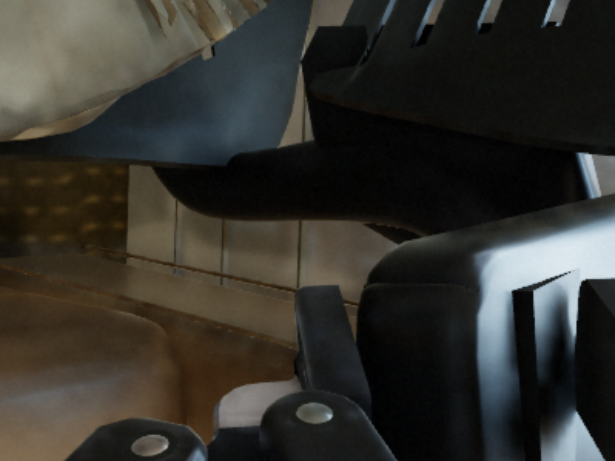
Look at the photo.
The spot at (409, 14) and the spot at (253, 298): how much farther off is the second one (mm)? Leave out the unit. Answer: 279
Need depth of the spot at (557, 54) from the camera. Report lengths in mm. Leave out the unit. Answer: 332
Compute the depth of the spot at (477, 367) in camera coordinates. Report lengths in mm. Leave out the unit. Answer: 147
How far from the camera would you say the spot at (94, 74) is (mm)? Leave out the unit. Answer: 348
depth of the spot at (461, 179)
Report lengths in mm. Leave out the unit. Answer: 354
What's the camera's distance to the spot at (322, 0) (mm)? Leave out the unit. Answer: 659
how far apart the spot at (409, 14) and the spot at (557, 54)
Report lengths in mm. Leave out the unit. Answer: 65
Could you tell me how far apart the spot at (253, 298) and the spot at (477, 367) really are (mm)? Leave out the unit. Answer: 515
